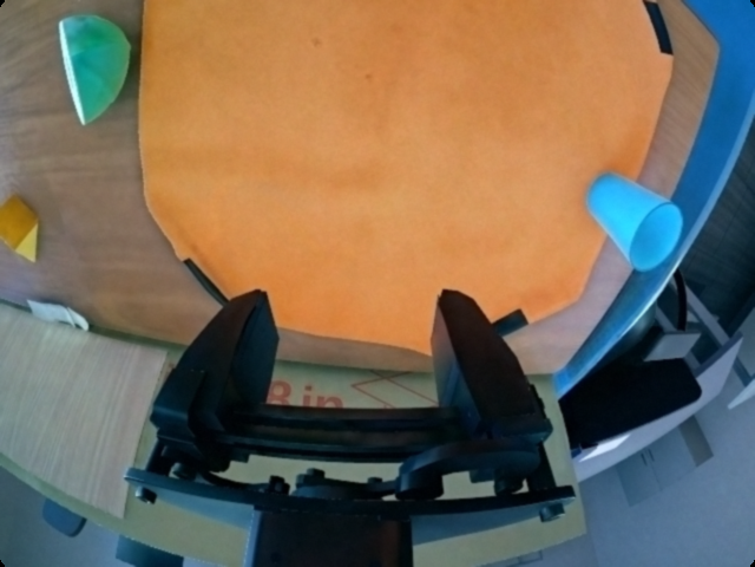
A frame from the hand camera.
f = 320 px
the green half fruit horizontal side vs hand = left
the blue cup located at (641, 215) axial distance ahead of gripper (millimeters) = 35
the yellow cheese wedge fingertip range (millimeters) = 267
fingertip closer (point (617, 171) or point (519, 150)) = point (519, 150)
